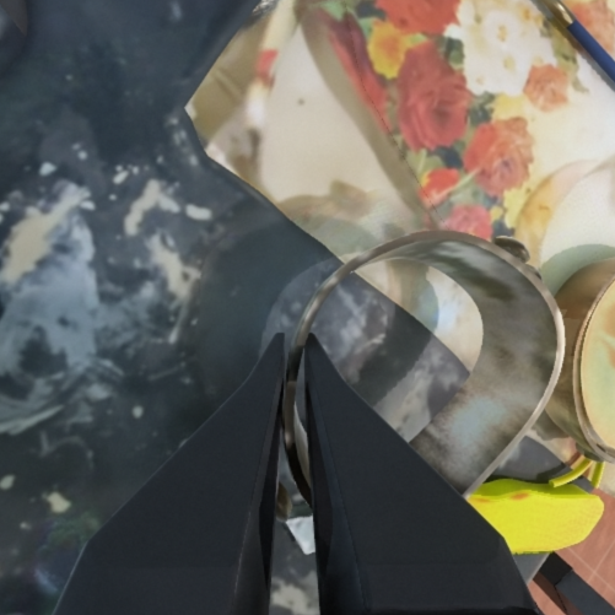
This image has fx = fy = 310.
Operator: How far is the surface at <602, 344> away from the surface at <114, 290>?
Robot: roughly 21.4 cm
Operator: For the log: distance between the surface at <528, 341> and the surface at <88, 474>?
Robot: roughly 18.0 cm
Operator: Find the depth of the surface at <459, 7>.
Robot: roughly 13.5 cm
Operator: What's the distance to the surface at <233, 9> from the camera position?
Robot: roughly 11.5 cm
